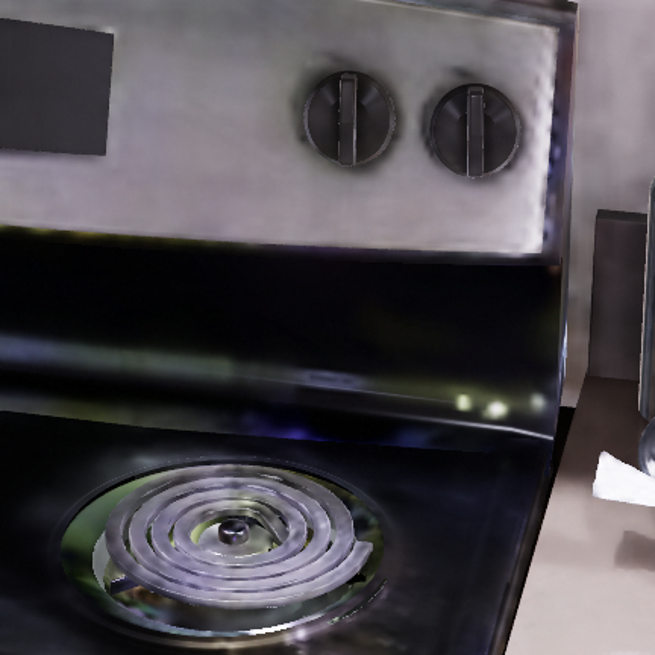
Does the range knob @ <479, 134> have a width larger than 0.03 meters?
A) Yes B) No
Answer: A
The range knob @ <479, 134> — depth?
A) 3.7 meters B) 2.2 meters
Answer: B
